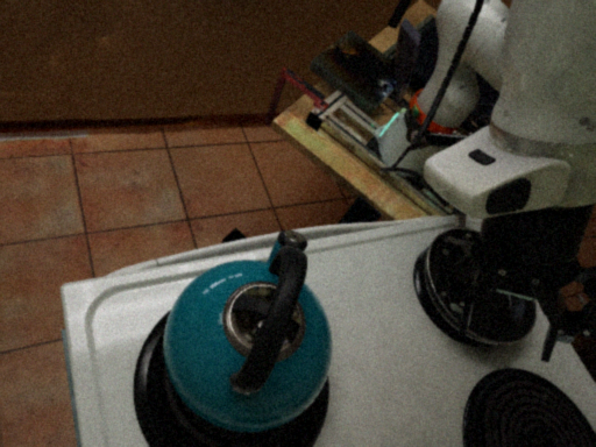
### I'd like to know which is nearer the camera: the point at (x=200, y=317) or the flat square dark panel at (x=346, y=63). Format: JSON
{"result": "point at (x=200, y=317)"}

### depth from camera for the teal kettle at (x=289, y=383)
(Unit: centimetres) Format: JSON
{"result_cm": 48.0}

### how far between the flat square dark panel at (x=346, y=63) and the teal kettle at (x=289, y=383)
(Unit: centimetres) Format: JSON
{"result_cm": 92.2}

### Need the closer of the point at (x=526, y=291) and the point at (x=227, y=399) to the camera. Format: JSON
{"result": "point at (x=526, y=291)"}

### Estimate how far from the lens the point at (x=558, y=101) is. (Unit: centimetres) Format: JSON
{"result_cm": 28.3}

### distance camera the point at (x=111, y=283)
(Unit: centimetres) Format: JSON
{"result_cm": 58.3}

